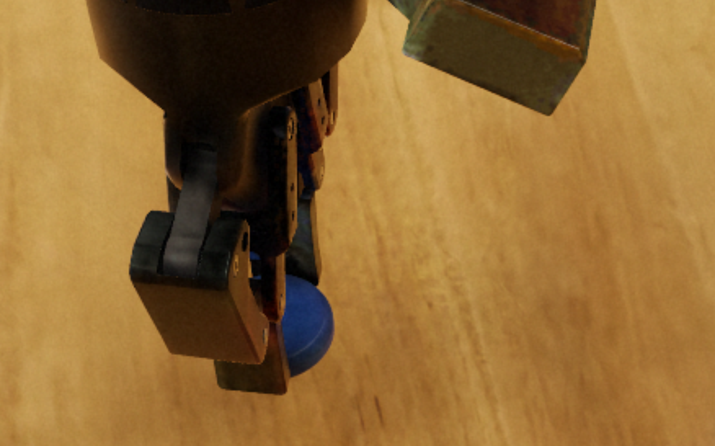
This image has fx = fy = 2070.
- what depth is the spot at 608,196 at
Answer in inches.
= 28.8
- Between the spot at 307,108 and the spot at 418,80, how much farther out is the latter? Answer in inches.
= 7.6
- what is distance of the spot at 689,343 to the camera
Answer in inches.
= 27.0
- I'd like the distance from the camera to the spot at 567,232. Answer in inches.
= 28.4
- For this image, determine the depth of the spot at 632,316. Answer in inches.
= 27.3
